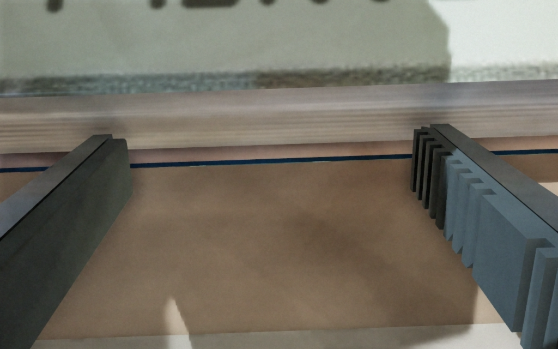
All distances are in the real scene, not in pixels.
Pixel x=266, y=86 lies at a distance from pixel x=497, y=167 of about 0.036 m.
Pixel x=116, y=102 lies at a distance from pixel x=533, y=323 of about 0.071 m.
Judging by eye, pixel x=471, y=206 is 0.068 m from the camera.
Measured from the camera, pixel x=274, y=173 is 0.109 m away.
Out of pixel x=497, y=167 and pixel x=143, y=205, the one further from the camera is pixel x=143, y=205.
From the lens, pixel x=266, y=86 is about 0.077 m away.
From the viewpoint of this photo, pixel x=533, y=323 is 0.052 m away.
